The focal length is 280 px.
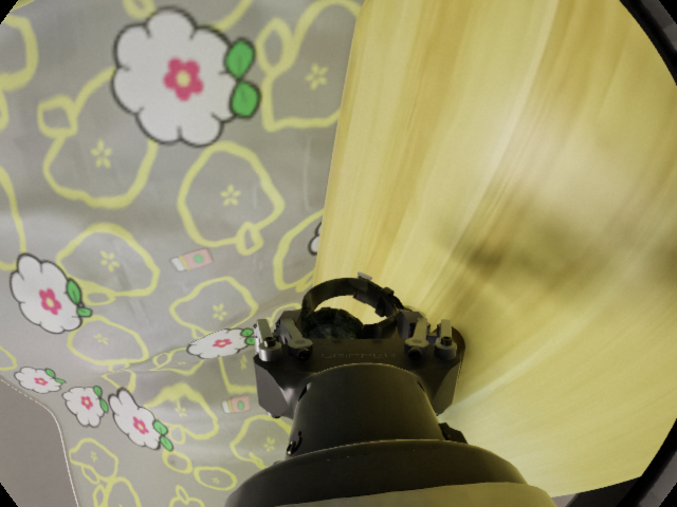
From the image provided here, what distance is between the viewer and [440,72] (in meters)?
0.22

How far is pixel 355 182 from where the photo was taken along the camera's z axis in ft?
1.34

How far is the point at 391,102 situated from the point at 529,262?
229 mm

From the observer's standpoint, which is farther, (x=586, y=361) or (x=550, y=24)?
(x=586, y=361)

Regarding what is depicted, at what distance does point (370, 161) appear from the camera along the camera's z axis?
0.36 metres

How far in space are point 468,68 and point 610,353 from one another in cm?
27.5

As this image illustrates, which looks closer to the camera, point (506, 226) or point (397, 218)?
point (506, 226)

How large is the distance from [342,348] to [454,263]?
20.4 centimetres

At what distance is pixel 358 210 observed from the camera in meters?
0.42

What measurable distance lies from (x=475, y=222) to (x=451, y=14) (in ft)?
0.68

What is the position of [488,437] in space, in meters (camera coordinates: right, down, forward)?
(0.200, 0.246, 0.282)

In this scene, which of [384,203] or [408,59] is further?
[384,203]

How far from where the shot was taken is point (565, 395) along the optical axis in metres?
0.18

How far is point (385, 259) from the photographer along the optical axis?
397 mm

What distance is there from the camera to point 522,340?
0.23 m

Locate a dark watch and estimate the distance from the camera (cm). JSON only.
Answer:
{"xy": [332, 320], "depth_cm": 17.8}

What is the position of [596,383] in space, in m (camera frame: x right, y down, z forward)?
(0.226, 0.114, 0.154)

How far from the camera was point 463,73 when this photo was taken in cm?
20.3
